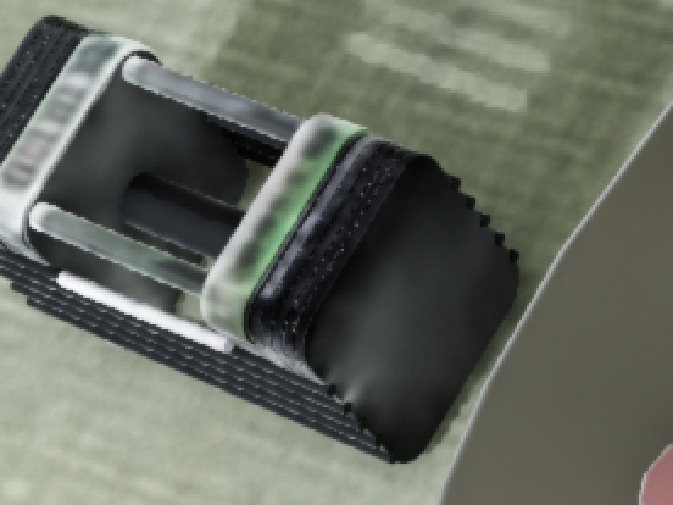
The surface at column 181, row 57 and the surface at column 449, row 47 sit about nineteen centimetres from each other.
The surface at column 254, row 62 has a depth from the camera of two hundred sixty-five centimetres.
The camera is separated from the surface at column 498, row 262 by two hundred forty-five centimetres.
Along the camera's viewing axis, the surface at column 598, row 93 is two hundred fifty-three centimetres out.
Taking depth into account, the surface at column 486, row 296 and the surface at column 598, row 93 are sixteen centimetres apart.
